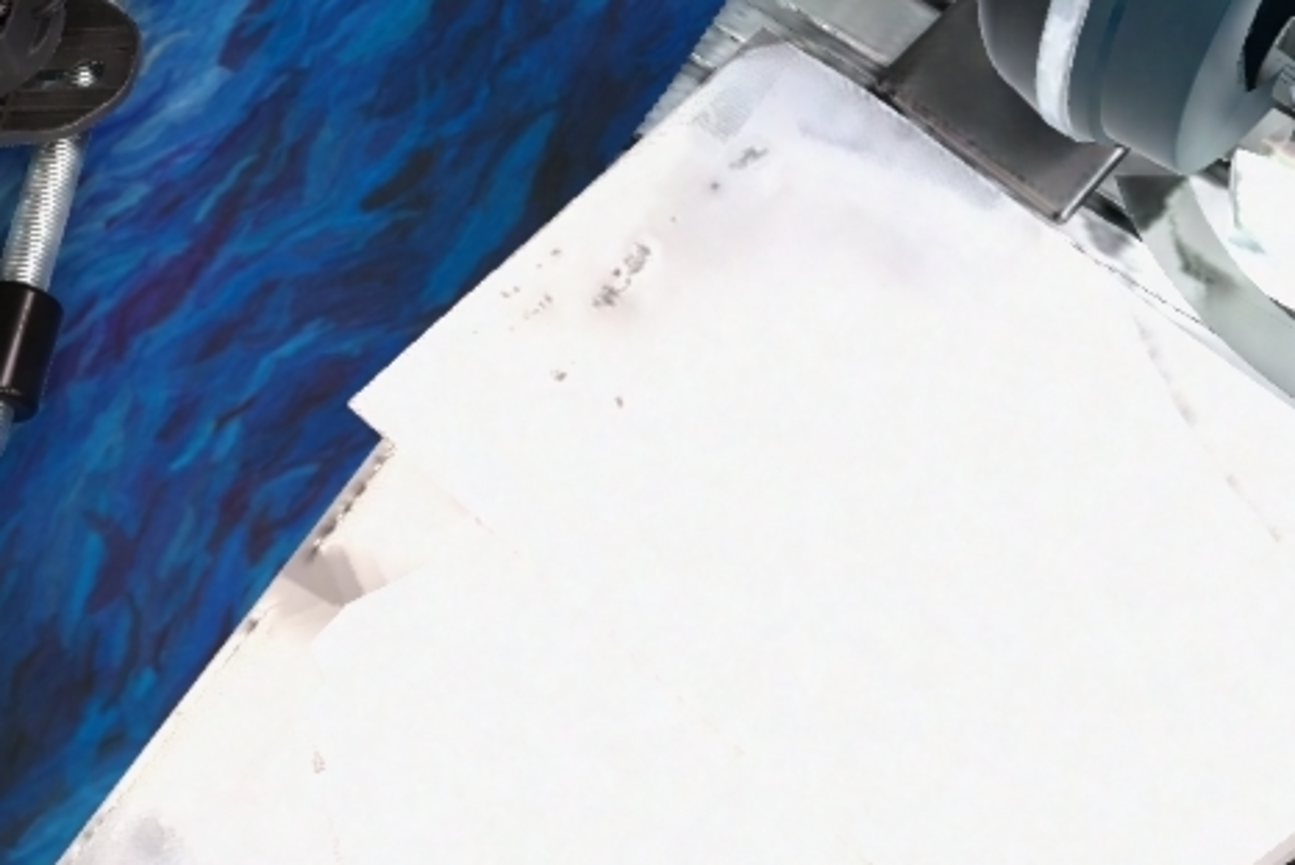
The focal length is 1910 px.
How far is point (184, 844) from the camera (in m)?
0.573
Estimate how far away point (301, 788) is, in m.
0.582
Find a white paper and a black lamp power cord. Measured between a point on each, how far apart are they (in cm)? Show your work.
White paper: pixel (810, 451), depth ~ 63.7 cm
Black lamp power cord: pixel (54, 4), depth ~ 61.4 cm
Difference in the image plane ~ 28.2 cm
Depth difference = 63.7 - 61.4 = 2.3 cm
Straight-line distance = sqrt(difference in the image plane**2 + depth difference**2) = sqrt(28.2**2 + 2.3**2) = 28.3 cm
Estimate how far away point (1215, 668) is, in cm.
60.9
